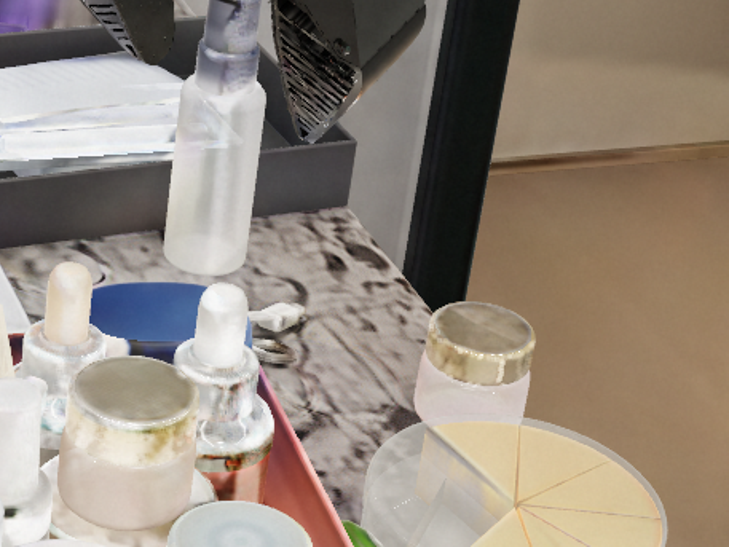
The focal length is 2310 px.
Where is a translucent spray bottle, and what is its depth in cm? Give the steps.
Position in the image: (201, 233)
Edge pixels: (172, 172), (255, 182)
Span in pixels = √((255 − 172)² + (182 − 172)²) = 84 px
Physical span ≈ 2.9 cm
Depth = focal length × physical span ÷ span in pixels = 2310 × 2.9 ÷ 84 = 79.8 cm
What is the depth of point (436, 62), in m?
1.204
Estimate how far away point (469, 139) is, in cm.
122.0
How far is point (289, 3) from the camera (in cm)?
54.9
